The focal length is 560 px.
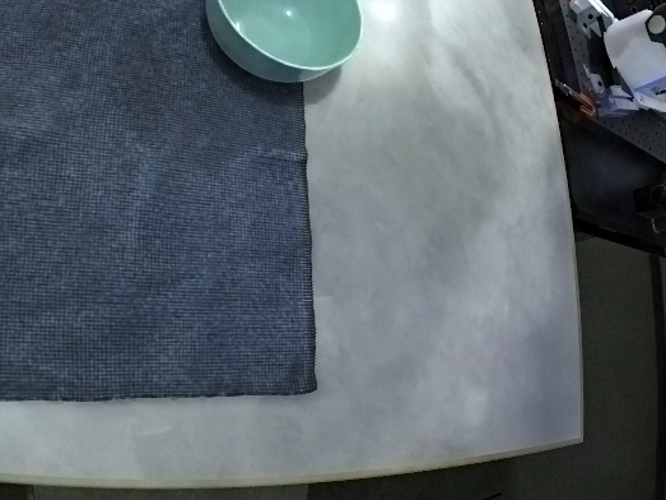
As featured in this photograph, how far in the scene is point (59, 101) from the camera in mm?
403

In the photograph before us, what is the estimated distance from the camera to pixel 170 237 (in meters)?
0.44

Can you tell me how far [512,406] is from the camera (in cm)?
60.9

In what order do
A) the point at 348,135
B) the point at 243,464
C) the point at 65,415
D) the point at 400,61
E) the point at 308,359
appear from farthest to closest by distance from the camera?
1. the point at 400,61
2. the point at 348,135
3. the point at 308,359
4. the point at 243,464
5. the point at 65,415

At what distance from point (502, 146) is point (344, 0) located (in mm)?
294

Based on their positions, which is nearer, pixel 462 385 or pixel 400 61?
pixel 462 385

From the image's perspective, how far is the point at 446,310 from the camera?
0.58 m

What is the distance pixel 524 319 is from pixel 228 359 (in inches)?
14.73

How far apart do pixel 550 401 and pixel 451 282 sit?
8.57 inches

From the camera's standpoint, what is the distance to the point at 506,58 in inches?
29.44

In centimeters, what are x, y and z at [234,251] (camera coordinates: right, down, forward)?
(-8.1, 0.2, 46.3)

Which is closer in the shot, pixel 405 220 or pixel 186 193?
pixel 186 193

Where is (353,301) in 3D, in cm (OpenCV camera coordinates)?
(1.9, 4.8, 52.0)

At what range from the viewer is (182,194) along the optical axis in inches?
17.63

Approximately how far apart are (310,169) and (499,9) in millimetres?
470

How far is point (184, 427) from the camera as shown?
0.41 m

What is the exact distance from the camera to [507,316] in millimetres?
631
